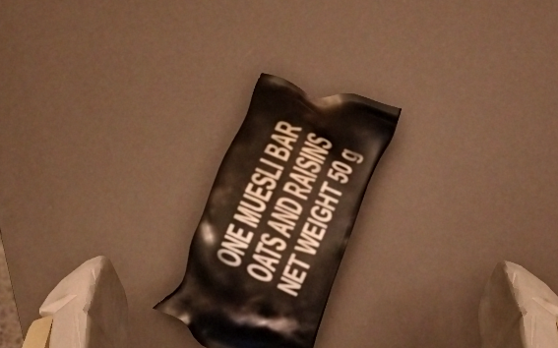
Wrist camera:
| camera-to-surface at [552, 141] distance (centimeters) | 17.9 |
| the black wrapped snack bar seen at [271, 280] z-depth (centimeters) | 16.3 |
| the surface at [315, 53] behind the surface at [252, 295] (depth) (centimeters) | 3.1 |
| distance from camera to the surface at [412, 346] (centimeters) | 16.8 |
